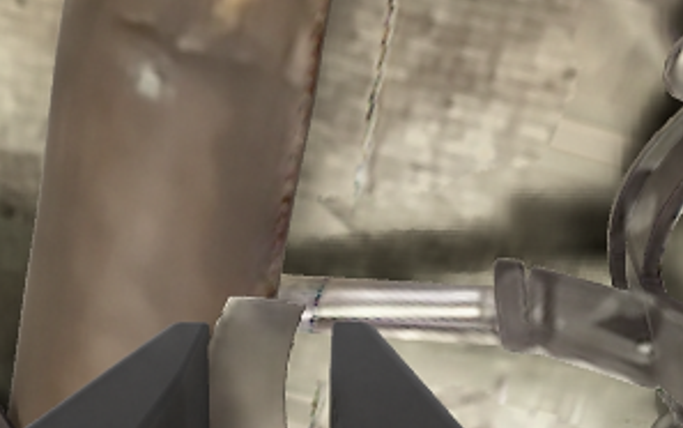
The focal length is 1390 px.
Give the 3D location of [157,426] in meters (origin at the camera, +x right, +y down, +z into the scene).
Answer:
(-0.011, 0.012, 0.080)

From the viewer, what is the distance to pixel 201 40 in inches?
6.31

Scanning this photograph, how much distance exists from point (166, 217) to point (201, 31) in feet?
0.080

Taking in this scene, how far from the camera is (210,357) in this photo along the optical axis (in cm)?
10.5

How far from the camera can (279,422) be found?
0.106 meters

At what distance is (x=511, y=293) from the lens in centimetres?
19.6

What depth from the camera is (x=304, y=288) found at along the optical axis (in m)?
0.206

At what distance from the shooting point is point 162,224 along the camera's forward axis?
0.170m

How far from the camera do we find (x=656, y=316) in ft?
0.612

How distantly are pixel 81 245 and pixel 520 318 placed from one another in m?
0.063

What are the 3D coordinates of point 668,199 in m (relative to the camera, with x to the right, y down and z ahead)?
(0.043, -0.002, 0.185)

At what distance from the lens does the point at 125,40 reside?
16.1 centimetres

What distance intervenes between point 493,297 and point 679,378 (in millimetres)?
29

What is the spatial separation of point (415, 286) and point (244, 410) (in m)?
0.100

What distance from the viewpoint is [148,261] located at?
0.173 meters

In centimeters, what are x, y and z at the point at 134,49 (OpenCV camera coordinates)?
(-2.4, -1.9, 16.1)
